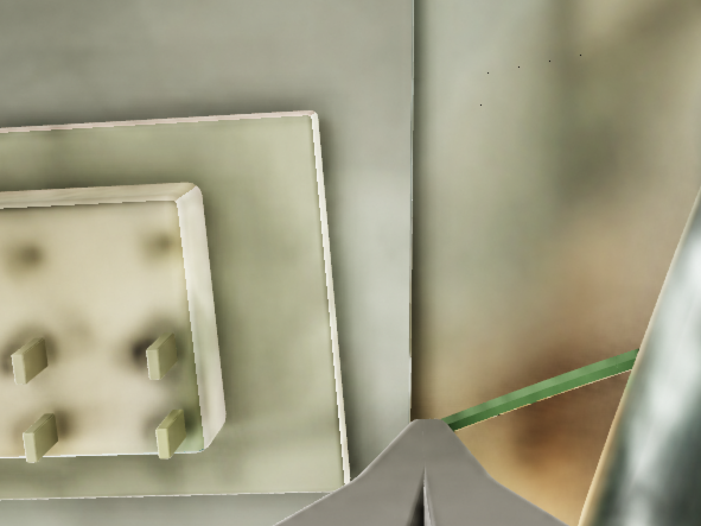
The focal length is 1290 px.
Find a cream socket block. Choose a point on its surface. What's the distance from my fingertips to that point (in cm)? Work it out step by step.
Where the fingertips would meet: at (428, 462), depth ≈ 17.2 cm
Cream socket block: at (189, 287), depth ≈ 16.4 cm
Ahead = object depth − fingertip depth = 16.4 − 17.2 = -0.8 cm
Right of the fingertips ≈ -3.0 cm
Down from the fingertips ≈ -2.4 cm
Distance = √(ahead² + right² + down²) = √((-0.8)² + (-3.0)² + (-2.4)²) = 3.9 cm
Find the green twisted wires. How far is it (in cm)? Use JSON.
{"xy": [514, 403], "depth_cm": 16.4}
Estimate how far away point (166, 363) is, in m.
0.161
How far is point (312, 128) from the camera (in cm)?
16.8
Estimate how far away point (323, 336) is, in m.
0.174
